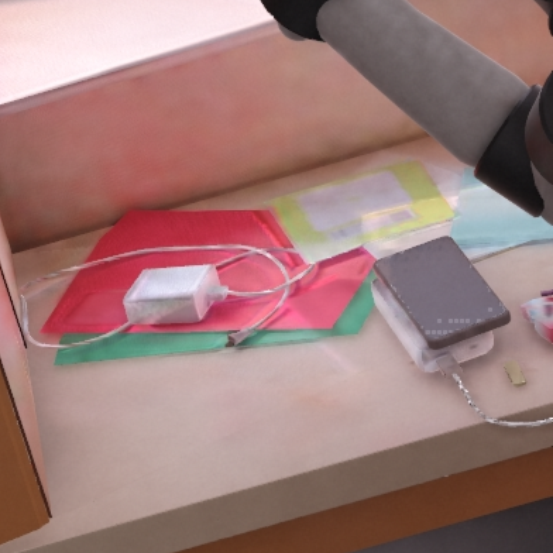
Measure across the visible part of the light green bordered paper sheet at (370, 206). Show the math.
Physical span ~ 15.3 cm
Edges: (284, 233), (437, 186)
Apparent span = sqrt((437 - 284)**2 + (233 - 186)**2) = 160 px
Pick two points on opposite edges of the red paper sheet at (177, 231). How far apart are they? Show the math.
Physical span ~ 18.2 cm
Edges: (101, 237), (279, 225)
Apparent span = sqrt((279 - 101)**2 + (237 - 225)**2) = 178 px
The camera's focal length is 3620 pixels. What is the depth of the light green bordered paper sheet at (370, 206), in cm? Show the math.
Depth = focal length * physical span / apparent span = 3620 * 15.3 / 160 = 346.2 cm
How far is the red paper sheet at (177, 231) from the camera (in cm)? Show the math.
Depth = focal length * physical span / apparent span = 3620 * 18.2 / 178 = 370.1 cm
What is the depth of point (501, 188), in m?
2.808
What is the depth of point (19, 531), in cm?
311.6
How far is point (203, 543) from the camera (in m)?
3.111
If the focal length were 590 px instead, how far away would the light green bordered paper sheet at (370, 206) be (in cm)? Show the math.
Depth = focal length * physical span / apparent span = 590 * 15.3 / 160 = 56.4 cm
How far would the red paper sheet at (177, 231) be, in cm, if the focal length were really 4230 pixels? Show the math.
Depth = focal length * physical span / apparent span = 4230 * 18.2 / 178 = 432.5 cm
